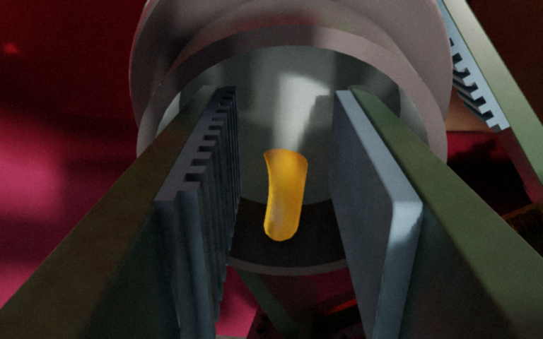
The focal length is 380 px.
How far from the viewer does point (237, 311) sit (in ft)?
0.841

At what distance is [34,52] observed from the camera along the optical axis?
15.2 centimetres

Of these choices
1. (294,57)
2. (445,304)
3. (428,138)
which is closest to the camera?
(445,304)

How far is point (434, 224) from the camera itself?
0.117ft

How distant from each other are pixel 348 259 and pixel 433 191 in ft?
0.090

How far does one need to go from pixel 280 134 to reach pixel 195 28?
0.127ft

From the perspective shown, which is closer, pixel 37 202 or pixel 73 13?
pixel 73 13

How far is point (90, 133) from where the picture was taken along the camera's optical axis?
17.4 centimetres

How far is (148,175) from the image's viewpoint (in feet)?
0.140

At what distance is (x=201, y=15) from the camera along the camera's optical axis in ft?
0.239

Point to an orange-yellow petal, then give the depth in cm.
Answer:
(281,171), 10.2 cm

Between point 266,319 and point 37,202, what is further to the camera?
point 37,202

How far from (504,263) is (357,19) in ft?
0.158

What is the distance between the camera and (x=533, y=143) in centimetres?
9.1

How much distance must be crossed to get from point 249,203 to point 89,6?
102mm

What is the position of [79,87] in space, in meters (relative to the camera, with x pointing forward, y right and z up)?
(0.161, -0.082, 0.035)

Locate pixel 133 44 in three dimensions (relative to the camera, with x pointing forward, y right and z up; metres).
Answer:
(0.084, -0.031, 0.028)

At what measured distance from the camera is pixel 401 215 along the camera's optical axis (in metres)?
0.038
